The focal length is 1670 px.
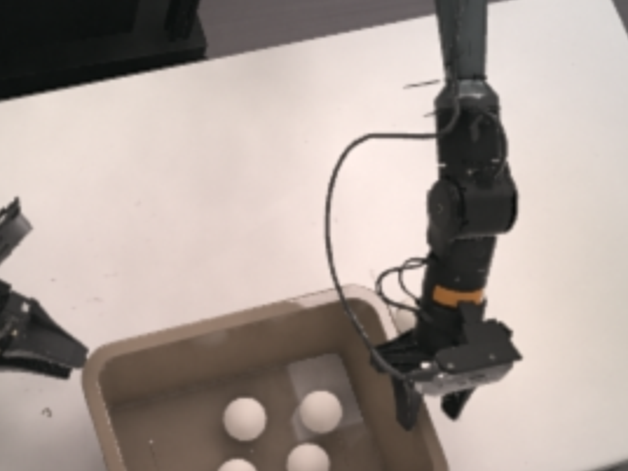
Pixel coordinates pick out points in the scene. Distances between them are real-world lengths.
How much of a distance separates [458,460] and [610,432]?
0.556ft

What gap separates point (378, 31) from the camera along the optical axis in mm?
1855

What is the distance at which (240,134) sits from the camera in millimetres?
1764

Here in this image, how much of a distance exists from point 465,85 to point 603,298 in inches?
16.80

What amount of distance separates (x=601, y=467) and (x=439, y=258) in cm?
36.3

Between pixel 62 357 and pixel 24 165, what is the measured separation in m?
0.280

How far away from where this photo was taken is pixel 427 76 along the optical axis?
184.5cm

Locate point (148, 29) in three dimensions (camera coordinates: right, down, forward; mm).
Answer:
(-234, -291, 2374)

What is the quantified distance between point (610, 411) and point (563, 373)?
0.061m

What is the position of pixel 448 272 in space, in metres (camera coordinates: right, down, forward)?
(0.118, 0.033, 1.470)

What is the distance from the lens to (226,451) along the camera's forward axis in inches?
63.49

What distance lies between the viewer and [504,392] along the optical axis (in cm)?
170.9

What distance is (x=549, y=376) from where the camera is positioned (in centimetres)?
172.7

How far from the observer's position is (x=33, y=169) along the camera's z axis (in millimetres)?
1695

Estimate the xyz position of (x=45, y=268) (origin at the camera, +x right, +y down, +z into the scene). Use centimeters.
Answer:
(-26.6, 3.3, 165.4)

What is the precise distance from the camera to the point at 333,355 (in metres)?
1.681

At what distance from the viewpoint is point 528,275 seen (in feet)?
5.809
